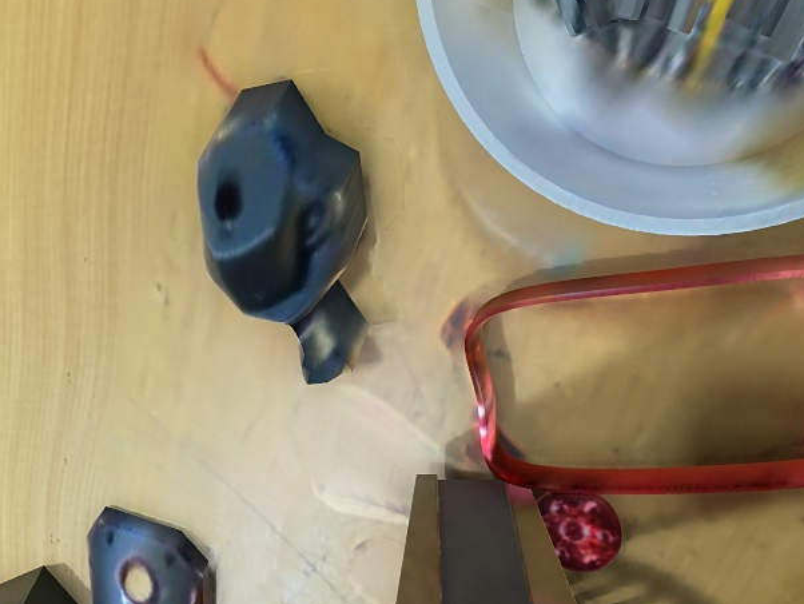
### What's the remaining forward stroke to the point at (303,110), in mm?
16 mm in the pointing direction.

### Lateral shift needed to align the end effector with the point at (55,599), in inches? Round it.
5 in to the left to line up with the point at (55,599).

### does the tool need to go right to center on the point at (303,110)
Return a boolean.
False

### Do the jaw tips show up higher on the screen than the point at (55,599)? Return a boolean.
True.

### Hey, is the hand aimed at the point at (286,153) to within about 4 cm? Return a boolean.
False

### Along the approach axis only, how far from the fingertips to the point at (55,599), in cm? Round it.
Approx. 4 cm.

